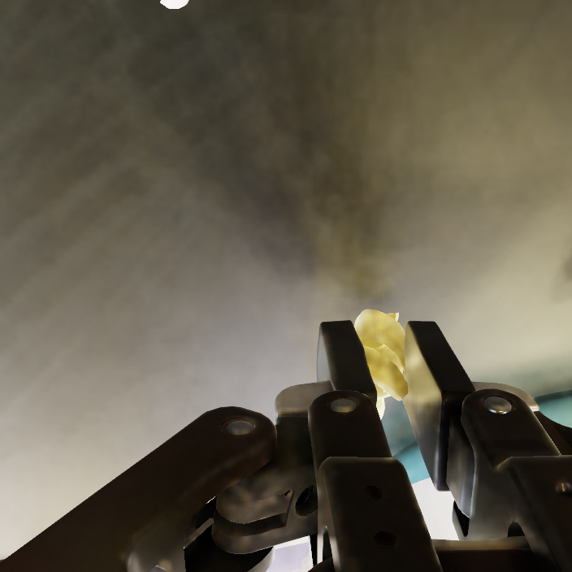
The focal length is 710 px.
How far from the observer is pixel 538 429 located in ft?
0.393

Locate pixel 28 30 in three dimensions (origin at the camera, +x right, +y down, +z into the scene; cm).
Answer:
(-3.2, -3.1, 8.6)

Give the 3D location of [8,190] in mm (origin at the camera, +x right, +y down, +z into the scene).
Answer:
(-45, -15, 115)

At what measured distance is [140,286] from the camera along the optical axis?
0.154 meters

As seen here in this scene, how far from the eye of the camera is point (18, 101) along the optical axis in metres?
0.097

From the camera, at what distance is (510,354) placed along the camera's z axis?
263 mm

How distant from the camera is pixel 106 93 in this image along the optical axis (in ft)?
0.324

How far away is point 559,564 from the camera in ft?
0.284

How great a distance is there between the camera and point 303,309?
0.604 feet

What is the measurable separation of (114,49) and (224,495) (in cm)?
7.3

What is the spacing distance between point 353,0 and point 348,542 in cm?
6.9

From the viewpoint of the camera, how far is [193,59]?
0.315 ft

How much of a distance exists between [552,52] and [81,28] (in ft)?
0.234

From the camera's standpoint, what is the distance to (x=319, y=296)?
0.586 ft

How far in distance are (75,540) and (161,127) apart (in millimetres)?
59

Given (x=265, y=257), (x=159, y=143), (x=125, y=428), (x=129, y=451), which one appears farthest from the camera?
(x=129, y=451)

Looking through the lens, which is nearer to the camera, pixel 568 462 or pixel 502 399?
pixel 568 462

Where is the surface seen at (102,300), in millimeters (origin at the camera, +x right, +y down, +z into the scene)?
(-40, 3, 156)

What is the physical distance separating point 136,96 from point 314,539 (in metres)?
0.081

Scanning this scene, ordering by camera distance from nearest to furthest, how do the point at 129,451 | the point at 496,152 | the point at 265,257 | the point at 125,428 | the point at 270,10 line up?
the point at 270,10
the point at 496,152
the point at 265,257
the point at 125,428
the point at 129,451

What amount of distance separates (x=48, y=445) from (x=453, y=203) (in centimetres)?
16.8

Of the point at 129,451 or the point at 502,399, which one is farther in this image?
the point at 129,451
